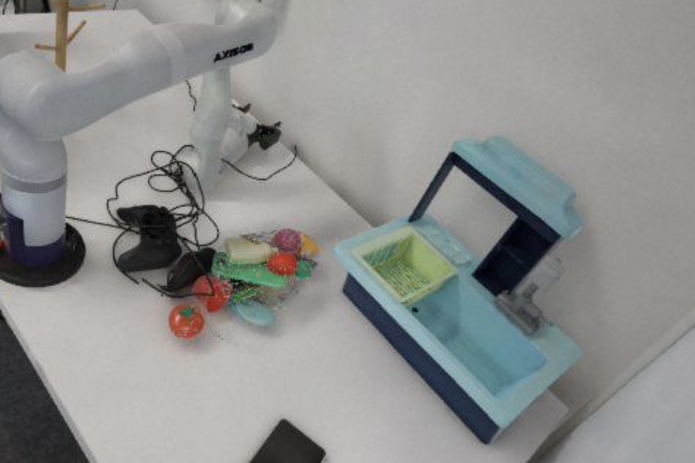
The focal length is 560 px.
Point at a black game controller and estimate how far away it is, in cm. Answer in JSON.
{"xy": [157, 243], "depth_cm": 96.6}
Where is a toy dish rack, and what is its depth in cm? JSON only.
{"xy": [425, 270], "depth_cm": 110.6}
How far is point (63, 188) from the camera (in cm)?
84.1
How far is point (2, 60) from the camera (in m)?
0.717
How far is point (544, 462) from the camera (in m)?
1.007
